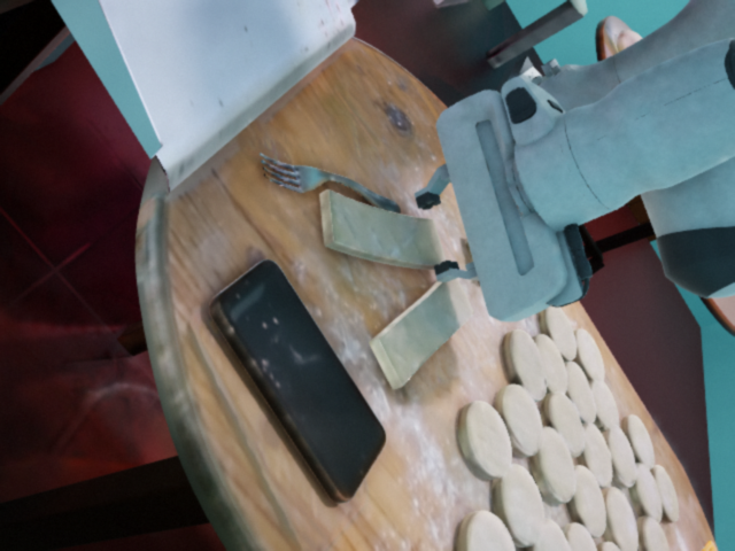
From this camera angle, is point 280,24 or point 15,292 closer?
point 280,24

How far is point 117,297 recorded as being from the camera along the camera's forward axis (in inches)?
48.63

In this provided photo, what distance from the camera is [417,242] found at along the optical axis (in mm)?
658

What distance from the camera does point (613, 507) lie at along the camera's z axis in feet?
2.565

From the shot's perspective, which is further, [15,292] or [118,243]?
[118,243]

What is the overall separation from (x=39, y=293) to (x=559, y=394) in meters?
0.814

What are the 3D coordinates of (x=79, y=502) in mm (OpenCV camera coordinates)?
(-251, 198, 621)

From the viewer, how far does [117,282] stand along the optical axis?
1.246 m

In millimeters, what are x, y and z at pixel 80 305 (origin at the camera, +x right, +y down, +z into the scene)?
(-472, 50, 1175)

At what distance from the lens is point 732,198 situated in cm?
55.1

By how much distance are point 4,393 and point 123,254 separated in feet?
1.097

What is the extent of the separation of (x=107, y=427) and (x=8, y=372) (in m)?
0.175

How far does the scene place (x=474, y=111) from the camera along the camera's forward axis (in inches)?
24.63

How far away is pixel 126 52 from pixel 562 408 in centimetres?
56.3

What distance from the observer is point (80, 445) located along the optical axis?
1.091 metres

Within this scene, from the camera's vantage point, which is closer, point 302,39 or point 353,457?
point 353,457

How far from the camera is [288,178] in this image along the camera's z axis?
0.558m
